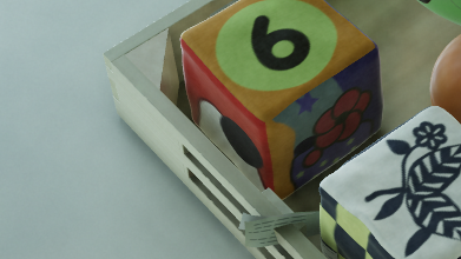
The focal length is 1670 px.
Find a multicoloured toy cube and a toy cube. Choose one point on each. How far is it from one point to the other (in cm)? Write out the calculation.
Multicoloured toy cube: at (284, 74), depth: about 85.8 cm
Toy cube: at (435, 216), depth: about 79.7 cm
Gap across the image: about 10.1 cm
Depth gap = 85.8 - 79.7 = 6.1 cm
Straight-line distance = sqrt(gap across the image^2 + depth gap^2) = sqrt(10.1^2 + 6.1^2) = 11.8 cm
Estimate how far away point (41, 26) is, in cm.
99.7
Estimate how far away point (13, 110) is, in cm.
95.6
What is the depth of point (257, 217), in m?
0.827
